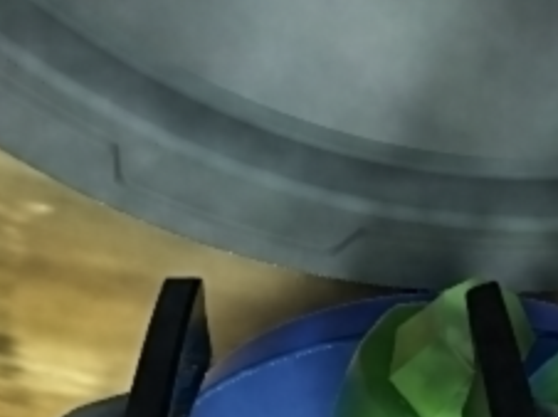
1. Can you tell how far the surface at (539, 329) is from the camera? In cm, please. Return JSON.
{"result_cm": 15.8}
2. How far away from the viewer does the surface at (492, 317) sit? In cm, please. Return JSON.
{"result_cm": 11.2}
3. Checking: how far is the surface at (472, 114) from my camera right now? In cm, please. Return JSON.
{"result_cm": 13.8}
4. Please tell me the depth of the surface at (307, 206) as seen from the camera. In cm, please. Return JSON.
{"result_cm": 14.9}
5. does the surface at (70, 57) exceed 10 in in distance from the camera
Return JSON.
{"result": false}
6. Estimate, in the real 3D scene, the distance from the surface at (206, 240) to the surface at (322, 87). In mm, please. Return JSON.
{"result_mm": 46}
